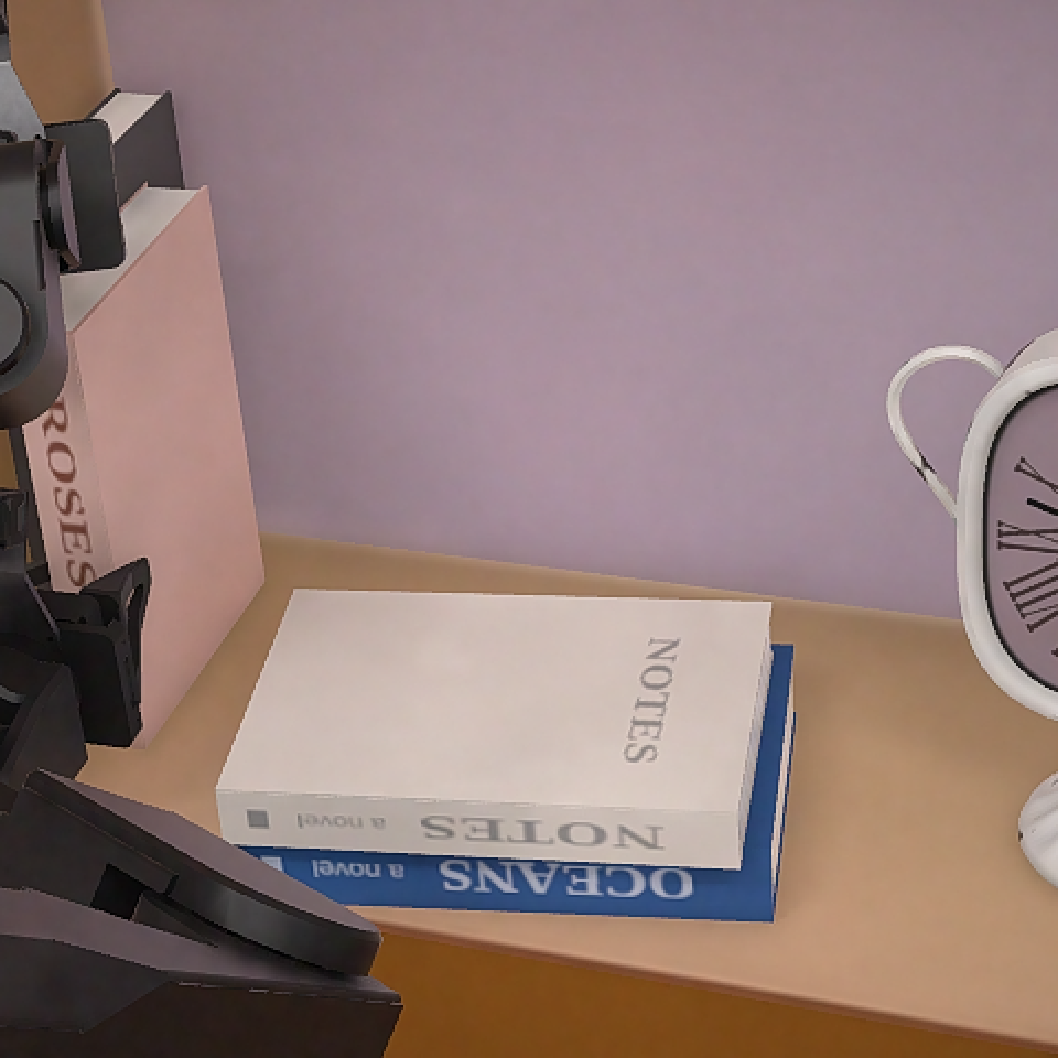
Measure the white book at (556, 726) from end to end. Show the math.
Real size ≈ 23.6 cm
Opposite edges: (247, 711), (760, 736)
Size in pixels = √((760 − 247)² + (736 − 711)²) = 514 px
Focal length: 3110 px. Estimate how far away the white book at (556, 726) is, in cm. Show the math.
Depth = focal length × real size ÷ size in pixels = 3110 × 23.6 ÷ 514 = 142.8 cm
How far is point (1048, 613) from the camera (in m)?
1.337
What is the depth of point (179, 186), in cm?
160.5
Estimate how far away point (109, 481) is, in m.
1.483
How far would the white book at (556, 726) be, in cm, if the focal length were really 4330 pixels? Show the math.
Depth = focal length × real size ÷ size in pixels = 4330 × 23.6 ÷ 514 = 198.8 cm
